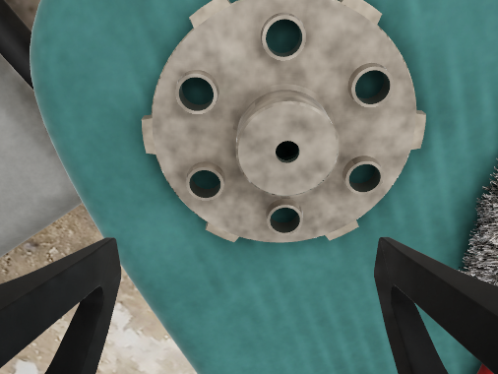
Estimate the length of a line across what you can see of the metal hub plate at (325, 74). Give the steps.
True size ≈ 12.7 cm
Edges: (143, 116), (425, 116)
Size in the image = 425 - 143 = 282 px
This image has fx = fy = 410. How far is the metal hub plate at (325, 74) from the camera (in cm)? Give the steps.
Distance from the camera = focal length · true size / size in the image = 410 · 12.7 / 282 = 18.5 cm
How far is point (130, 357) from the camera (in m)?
0.816
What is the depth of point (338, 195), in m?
0.203
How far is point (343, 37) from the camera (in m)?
0.172
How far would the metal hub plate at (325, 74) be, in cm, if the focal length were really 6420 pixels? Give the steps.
Distance from the camera = focal length · true size / size in the image = 6420 · 12.7 / 282 = 289.1 cm
